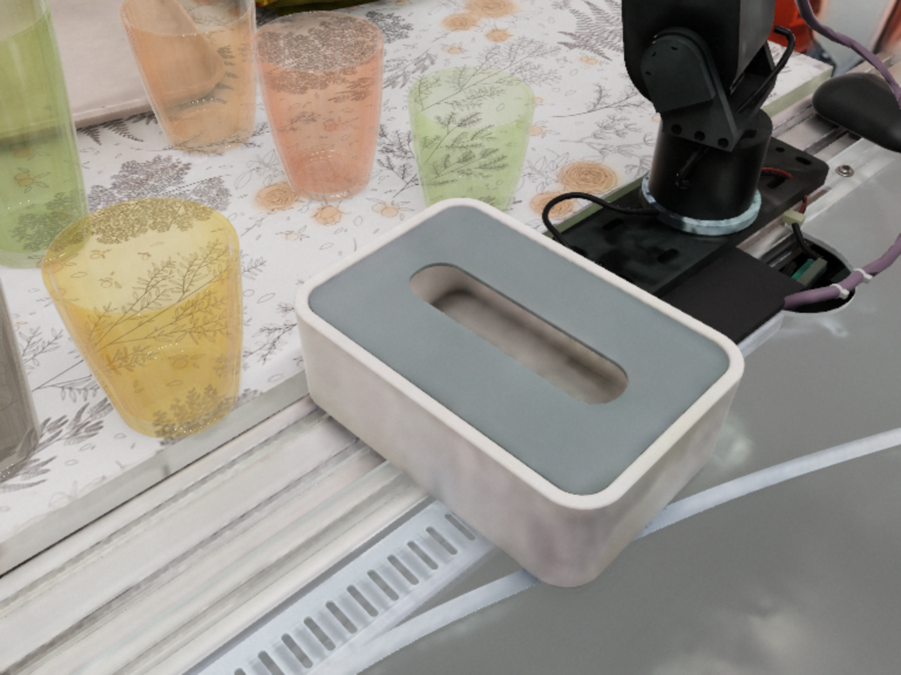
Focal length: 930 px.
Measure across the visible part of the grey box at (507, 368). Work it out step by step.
Real size ≈ 13.6 cm
Endpoints: (416, 483), (592, 262)
Size in pixels = √((592 − 416)² + (483 − 262)²) = 283 px
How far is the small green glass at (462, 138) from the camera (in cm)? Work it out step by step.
Real size ≈ 6.9 cm
Endpoints: (410, 135), (528, 142)
Size in pixels = √((528 − 410)² + (142 − 135)²) = 118 px
Distance = focal length × real size ÷ size in pixels = 930 × 6.9 ÷ 118 = 54.4 cm
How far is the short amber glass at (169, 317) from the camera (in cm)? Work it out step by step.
Real size ≈ 11.4 cm
Endpoints: (112, 203), (221, 420)
Size in pixels = √((221 − 112)² + (420 − 203)²) = 243 px
Distance = focal length × real size ÷ size in pixels = 930 × 11.4 ÷ 243 = 43.6 cm
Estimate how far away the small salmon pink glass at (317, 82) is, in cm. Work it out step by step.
Real size ≈ 11.6 cm
Endpoints: (317, 11), (317, 201)
Size in pixels = 201 − 11 = 190 px
Distance = focal length × real size ÷ size in pixels = 930 × 11.6 ÷ 190 = 56.8 cm
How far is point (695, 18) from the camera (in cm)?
47.0
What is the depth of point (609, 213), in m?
0.563
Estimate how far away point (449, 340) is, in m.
0.412
